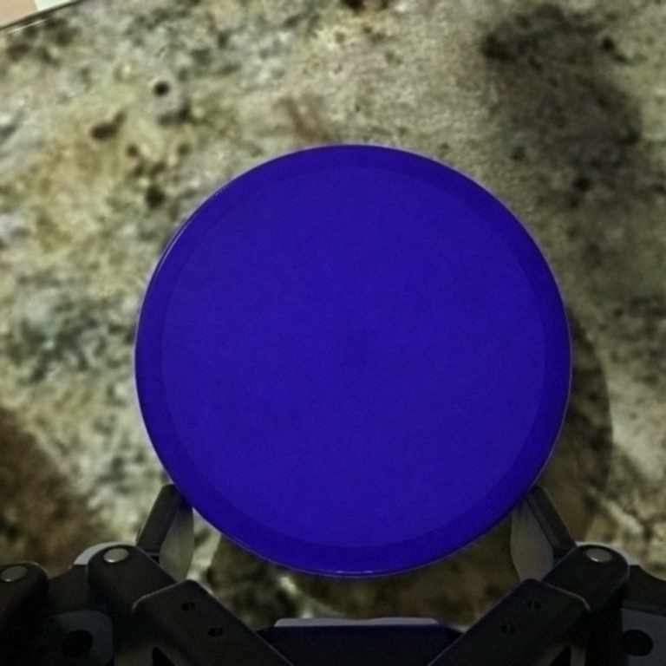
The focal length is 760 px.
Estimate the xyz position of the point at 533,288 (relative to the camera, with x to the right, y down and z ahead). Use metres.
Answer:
(0.052, -0.012, 0.197)

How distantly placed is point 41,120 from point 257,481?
0.13 metres

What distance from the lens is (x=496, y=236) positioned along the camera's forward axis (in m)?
0.20

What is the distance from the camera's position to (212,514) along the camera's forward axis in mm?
187

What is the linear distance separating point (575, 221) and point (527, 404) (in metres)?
0.07

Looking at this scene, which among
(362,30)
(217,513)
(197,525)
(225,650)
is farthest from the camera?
(362,30)

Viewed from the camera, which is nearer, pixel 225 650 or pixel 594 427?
pixel 225 650

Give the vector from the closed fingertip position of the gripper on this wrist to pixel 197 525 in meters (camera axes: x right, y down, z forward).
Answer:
(-0.044, 0.009, 0.002)

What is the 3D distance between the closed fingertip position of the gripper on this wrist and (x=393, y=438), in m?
0.03

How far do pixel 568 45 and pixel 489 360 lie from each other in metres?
0.11

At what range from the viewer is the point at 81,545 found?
0.21 meters

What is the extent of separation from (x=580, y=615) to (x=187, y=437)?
0.332ft

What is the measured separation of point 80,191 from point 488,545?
16.1cm

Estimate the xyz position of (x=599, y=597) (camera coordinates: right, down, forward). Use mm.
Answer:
(50, 49, 141)

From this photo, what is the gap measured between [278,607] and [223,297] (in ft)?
0.29

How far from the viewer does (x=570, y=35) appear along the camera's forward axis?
0.24m

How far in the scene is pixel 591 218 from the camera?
0.23 m

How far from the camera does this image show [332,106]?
0.774 feet

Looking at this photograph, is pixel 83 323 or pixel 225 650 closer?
pixel 225 650

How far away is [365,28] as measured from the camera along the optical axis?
240mm

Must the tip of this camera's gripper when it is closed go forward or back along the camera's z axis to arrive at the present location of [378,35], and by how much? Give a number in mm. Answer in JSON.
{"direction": "forward", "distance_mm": 27}

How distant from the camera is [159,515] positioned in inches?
7.01

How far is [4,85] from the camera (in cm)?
23.8

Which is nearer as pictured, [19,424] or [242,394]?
[242,394]

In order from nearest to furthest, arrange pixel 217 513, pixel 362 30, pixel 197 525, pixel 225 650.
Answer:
pixel 225 650 → pixel 217 513 → pixel 197 525 → pixel 362 30

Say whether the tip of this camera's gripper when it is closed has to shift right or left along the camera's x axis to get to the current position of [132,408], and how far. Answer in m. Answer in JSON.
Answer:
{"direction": "left", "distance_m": 0.064}

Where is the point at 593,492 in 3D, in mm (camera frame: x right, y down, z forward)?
(74, 46, 216)
